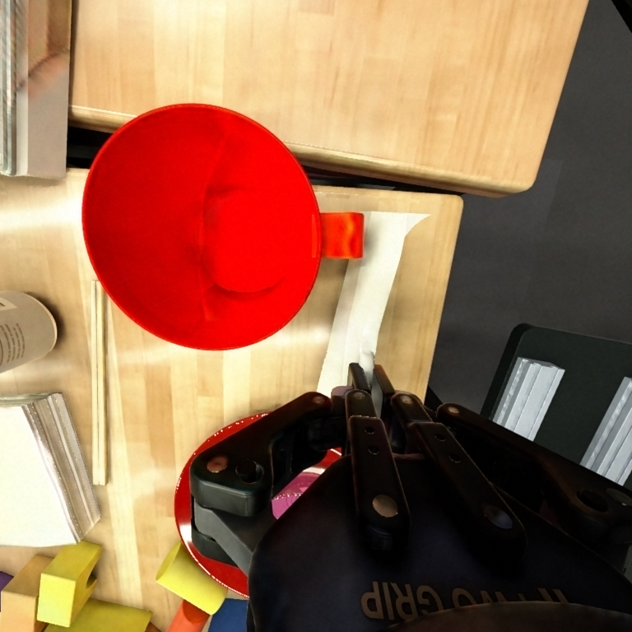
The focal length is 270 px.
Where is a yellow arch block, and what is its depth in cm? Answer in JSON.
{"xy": [74, 578], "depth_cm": 28.8}
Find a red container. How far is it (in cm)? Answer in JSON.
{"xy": [242, 254], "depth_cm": 23.5}
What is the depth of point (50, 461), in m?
0.259
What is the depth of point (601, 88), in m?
1.035
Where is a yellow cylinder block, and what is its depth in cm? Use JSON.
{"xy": [181, 573], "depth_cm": 29.0}
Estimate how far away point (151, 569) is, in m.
0.331
